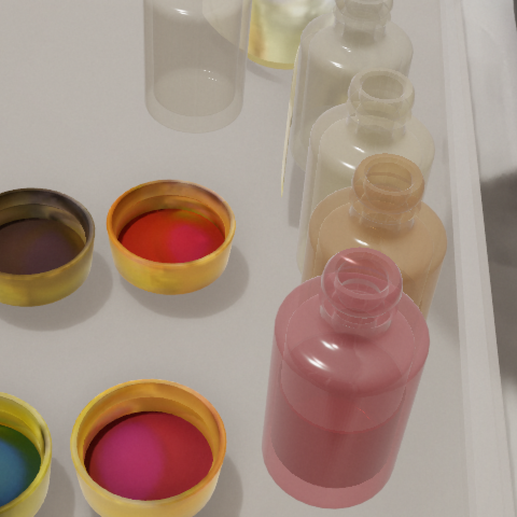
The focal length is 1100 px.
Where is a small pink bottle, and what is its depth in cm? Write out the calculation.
Pixel: (330, 353)
Opposite edges: (269, 369), (418, 386)
Apparent size = √((418 − 269)² + (386 − 369)²) = 150 px
True size ≈ 2.5 cm
Depth = focal length × true size / apparent size = 1100 × 2.5 / 150 = 18.3 cm
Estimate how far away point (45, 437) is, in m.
0.189
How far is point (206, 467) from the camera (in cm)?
19.6
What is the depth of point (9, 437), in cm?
19.7
